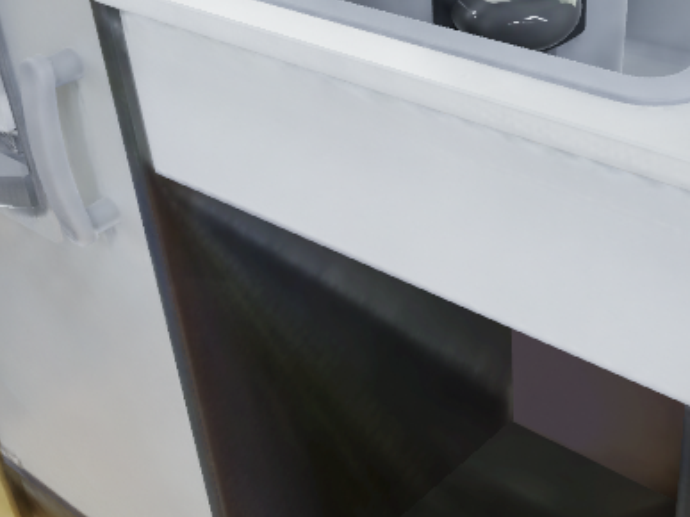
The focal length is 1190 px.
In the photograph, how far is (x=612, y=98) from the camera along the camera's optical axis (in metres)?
0.361

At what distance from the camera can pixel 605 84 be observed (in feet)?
1.200

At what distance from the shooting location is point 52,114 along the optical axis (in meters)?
0.552

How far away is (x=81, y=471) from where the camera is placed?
821 mm

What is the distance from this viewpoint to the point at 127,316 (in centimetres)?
65.0

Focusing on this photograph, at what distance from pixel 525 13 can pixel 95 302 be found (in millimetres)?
346

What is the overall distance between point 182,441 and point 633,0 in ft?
1.117

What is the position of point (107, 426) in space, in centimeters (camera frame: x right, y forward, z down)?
(-14.8, 74.7, 10.5)

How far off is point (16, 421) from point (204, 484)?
24.2cm

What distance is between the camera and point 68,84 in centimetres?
57.5

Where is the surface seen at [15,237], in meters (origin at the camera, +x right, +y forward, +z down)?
(-0.193, 0.709, -0.012)

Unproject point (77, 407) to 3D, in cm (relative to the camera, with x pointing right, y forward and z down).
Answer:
(-17.1, 76.8, 9.6)

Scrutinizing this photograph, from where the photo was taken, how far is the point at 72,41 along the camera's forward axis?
21.79 inches

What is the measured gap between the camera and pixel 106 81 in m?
0.548

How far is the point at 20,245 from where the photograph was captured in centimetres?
70.8

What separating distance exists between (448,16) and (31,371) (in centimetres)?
46.7
